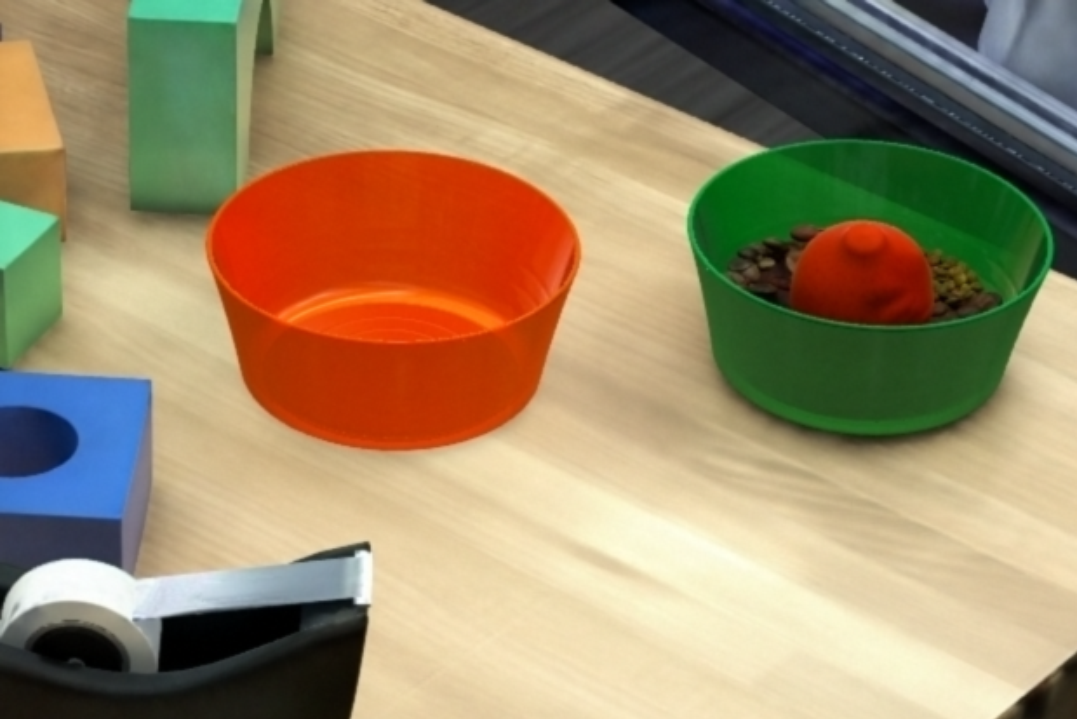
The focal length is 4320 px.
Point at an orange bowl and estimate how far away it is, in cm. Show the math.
Location: (425, 300)
Endpoints: (221, 300), (565, 300)
Span in pixels = 565 - 221 = 344 px
Physical span ≈ 10.8 cm
Depth = focal length * physical span / span in pixels = 4320 * 10.8 / 344 = 135.6 cm
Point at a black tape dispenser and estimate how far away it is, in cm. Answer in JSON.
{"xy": [282, 681], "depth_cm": 119.1}
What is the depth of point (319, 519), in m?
1.34
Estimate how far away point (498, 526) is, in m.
1.34
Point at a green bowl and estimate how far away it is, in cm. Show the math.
Location: (778, 364)
Endpoints: (701, 287), (1040, 287)
Span in pixels = 1040 - 701 = 339 px
Physical span ≈ 11.4 cm
Depth = focal length * physical span / span in pixels = 4320 * 11.4 / 339 = 145.3 cm
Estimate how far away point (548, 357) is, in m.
1.42
